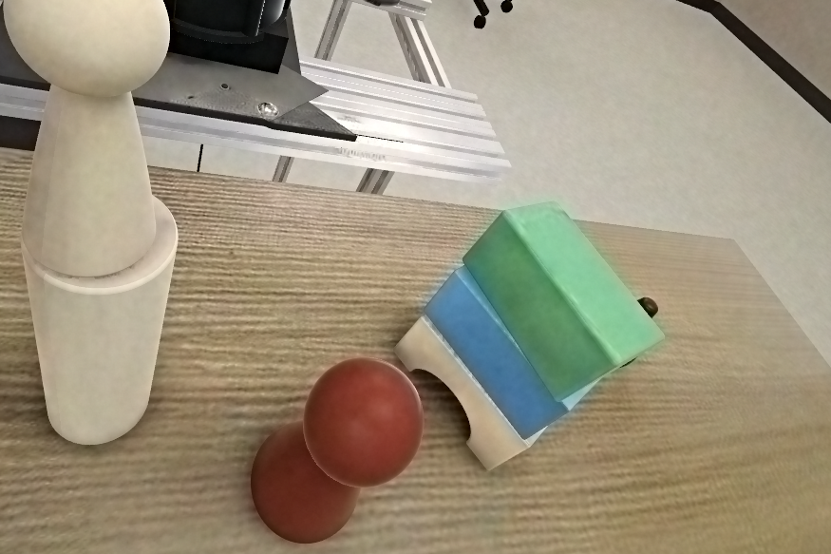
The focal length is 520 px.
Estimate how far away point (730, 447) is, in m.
0.26
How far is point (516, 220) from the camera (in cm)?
17.1
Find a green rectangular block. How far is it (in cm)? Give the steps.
Location: (587, 340)
Opposite edges: (505, 210), (611, 371)
Size in pixels = sqrt((611 - 505)^2 + (371 - 210)^2) = 193 px
Actual size: about 5.7 cm
Depth = focal length * actual size / size in pixels = 520 * 5.7 / 193 = 15.4 cm
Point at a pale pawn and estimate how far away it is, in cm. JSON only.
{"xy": [111, 22], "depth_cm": 6.8}
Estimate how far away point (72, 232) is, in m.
0.09
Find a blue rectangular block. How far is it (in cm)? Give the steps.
Location: (465, 321)
Opposite edges: (431, 299), (566, 413)
Size in pixels = sqrt((566 - 431)^2 + (413 - 299)^2) = 177 px
Actual size: about 6.0 cm
Depth = focal length * actual size / size in pixels = 520 * 6.0 / 177 = 17.6 cm
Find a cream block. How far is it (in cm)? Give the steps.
Location: (494, 436)
Opposite edges: (399, 340), (522, 452)
Size in pixels = sqrt((522 - 399)^2 + (452 - 340)^2) = 166 px
Actual size: about 6.1 cm
Depth = focal length * actual size / size in pixels = 520 * 6.1 / 166 = 19.1 cm
